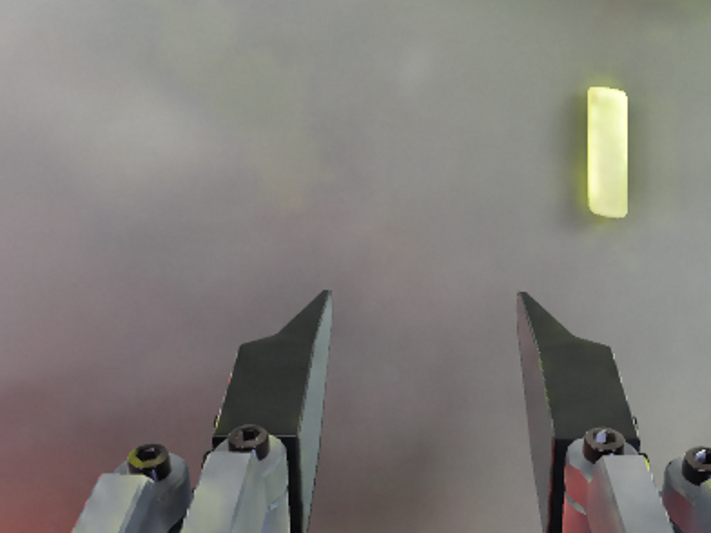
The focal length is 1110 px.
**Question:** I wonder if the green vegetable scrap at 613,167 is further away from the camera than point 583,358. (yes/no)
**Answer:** Yes

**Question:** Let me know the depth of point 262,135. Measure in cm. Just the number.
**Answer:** 25.7

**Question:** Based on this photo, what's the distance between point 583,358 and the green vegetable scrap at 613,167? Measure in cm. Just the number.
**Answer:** 8.5

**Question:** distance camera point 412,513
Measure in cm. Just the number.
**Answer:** 27.9

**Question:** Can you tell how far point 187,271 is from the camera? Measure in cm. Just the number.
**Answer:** 26.5

